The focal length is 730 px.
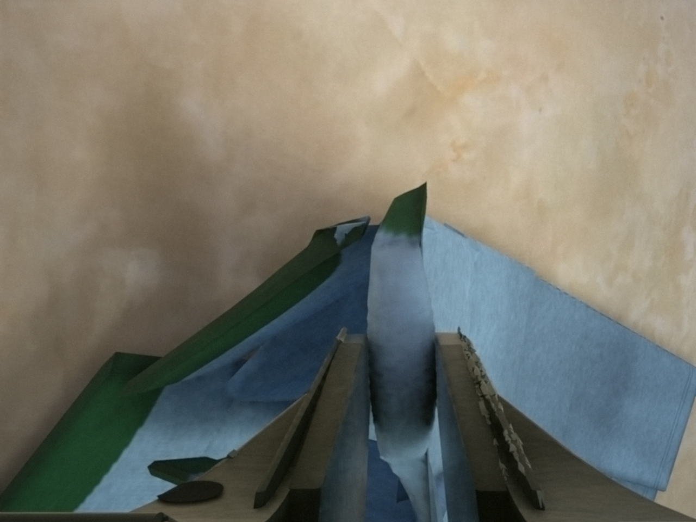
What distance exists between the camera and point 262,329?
211 mm

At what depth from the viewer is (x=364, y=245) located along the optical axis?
177mm

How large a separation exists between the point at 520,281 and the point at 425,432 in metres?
0.213

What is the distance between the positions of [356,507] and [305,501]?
0.044 meters

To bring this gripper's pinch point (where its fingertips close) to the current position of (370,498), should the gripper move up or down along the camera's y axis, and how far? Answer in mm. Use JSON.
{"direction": "down", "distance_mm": 60}

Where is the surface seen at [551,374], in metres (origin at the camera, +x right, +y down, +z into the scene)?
(0.108, 0.060, 0.385)

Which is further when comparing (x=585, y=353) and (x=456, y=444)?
(x=585, y=353)

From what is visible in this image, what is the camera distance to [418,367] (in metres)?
0.135

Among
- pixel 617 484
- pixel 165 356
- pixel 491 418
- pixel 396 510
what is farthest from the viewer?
pixel 396 510

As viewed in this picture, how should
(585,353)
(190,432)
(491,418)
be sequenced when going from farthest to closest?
(585,353) > (190,432) > (491,418)

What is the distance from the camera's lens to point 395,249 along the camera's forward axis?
0.482 ft

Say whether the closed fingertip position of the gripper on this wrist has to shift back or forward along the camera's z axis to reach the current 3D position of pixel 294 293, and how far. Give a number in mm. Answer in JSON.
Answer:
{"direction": "forward", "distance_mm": 43}

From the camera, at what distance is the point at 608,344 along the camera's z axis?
0.422m

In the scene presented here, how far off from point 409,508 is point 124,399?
0.090 meters

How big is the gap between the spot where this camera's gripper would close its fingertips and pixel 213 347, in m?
0.071

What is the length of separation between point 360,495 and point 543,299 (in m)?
0.266

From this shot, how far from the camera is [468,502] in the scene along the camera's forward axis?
0.276 feet

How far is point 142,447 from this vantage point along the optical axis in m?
0.231

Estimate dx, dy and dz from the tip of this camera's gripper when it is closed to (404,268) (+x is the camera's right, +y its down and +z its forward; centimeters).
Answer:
(0.1, -1.0, -0.1)

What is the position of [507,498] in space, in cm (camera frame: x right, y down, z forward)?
(1.6, 2.4, 7.5)

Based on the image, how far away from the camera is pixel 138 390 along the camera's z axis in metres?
0.197

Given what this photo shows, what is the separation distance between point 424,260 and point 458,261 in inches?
1.80

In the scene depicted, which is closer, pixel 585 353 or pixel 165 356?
pixel 165 356

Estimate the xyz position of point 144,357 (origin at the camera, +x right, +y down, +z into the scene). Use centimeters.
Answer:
(-6.0, 2.8, 21.4)

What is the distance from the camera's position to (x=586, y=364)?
0.411 m

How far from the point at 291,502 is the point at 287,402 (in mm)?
213
